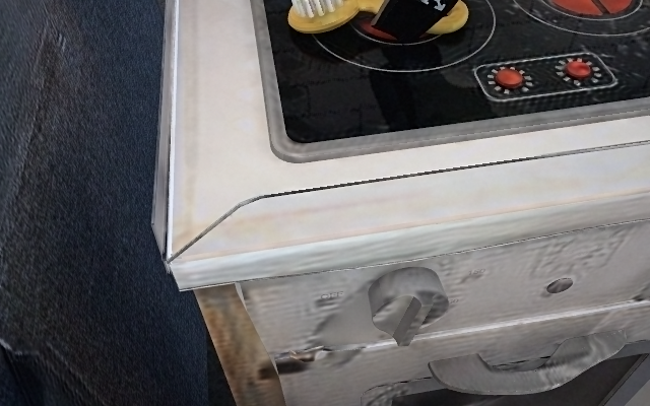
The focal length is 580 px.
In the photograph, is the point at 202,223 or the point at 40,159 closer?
the point at 202,223

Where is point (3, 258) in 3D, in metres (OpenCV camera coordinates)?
(-0.213, 0.037, 0.385)

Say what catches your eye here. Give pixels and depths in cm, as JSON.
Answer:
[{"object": "gray stove knob", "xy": [402, 307], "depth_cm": 27.5}]

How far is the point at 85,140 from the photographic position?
0.578m

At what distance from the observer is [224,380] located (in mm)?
912

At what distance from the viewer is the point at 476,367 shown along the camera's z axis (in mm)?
355

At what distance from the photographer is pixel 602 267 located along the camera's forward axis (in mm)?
311

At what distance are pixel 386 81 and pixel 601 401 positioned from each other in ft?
1.167

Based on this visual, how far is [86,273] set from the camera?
517mm

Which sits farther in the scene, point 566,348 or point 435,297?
point 566,348

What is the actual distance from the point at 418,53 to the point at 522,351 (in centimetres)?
20.0

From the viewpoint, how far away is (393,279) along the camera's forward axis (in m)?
0.276

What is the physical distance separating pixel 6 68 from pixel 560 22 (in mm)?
390

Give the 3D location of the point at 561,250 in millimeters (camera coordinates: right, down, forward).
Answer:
(118, 24, 291)

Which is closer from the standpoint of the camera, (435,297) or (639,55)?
(435,297)

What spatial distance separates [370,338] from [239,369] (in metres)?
0.077

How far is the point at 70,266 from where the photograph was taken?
0.487 m

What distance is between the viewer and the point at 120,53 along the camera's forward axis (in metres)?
0.764
